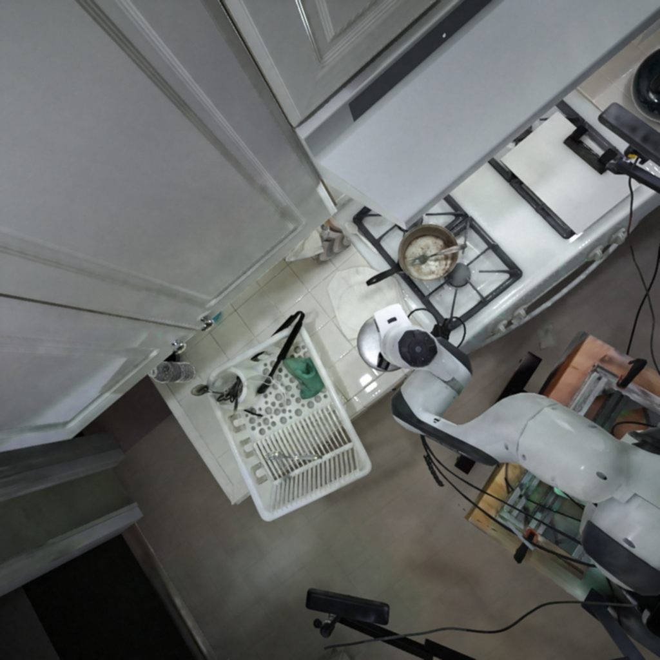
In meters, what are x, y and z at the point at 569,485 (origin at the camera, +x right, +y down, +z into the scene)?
(0.303, 0.196, 0.567)

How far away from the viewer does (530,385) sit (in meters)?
2.062

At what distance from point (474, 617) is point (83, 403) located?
199.3 cm

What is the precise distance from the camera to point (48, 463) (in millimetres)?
2009

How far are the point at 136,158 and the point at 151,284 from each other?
0.835 ft

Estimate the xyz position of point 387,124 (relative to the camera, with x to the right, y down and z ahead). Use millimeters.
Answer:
(84, -300, 653)

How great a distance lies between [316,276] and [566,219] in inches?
27.96

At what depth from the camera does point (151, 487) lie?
95.34 inches

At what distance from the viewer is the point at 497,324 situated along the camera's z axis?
1.289 metres

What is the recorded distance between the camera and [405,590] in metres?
2.098

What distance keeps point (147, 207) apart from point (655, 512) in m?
0.709

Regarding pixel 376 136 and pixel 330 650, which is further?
pixel 330 650

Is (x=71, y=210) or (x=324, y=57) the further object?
(x=324, y=57)

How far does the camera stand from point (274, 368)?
4.251ft

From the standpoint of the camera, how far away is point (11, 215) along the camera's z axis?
0.424 meters

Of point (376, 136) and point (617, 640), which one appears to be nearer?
point (376, 136)

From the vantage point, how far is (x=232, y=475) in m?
1.373
